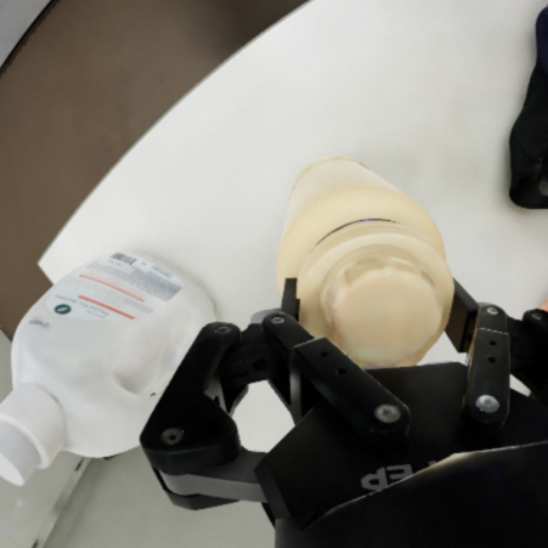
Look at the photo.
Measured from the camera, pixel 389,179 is 37 centimetres away.
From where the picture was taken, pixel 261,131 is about 36 centimetres away.
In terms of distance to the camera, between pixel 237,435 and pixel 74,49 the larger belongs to pixel 74,49.
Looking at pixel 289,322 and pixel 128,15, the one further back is pixel 128,15.
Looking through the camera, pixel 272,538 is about 69 centimetres away.
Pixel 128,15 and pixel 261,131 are 129 centimetres apart.
